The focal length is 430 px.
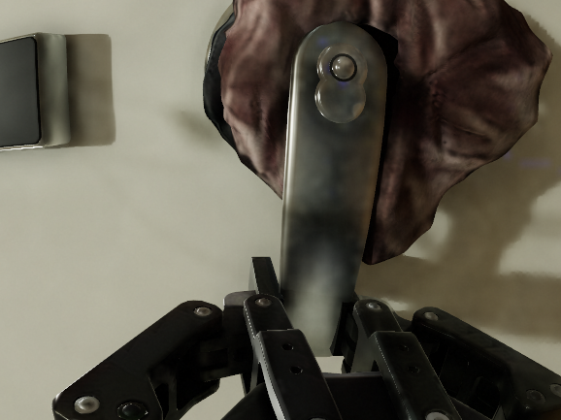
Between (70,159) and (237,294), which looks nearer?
(237,294)

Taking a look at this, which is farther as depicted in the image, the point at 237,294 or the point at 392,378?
the point at 237,294

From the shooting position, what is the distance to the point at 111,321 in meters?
0.21

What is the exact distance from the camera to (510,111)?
0.12m

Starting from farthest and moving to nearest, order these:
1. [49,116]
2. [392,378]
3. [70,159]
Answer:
[70,159] > [49,116] > [392,378]

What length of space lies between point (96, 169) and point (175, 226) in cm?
4.6

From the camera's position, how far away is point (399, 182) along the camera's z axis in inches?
4.92

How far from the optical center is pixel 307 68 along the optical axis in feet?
0.38

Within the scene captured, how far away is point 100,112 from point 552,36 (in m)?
0.22

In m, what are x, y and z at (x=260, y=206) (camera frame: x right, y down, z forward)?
(-0.009, -0.002, 0.192)

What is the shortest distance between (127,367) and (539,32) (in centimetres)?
21.6

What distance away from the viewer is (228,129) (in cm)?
14.7

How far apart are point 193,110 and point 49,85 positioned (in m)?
0.07

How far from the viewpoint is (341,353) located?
0.465ft

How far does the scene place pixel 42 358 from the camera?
0.702 feet

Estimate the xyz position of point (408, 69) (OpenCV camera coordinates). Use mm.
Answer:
(37, -41, 116)

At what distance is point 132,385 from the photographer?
0.269 ft

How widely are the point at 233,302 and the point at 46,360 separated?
156 millimetres

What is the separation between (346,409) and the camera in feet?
0.28

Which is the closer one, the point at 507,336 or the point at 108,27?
the point at 108,27

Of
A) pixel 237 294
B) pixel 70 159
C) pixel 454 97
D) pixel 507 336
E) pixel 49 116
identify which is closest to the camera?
pixel 454 97

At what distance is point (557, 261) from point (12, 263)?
294 mm

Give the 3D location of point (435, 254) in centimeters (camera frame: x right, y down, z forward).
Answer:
(7.5, 2.0, 19.8)
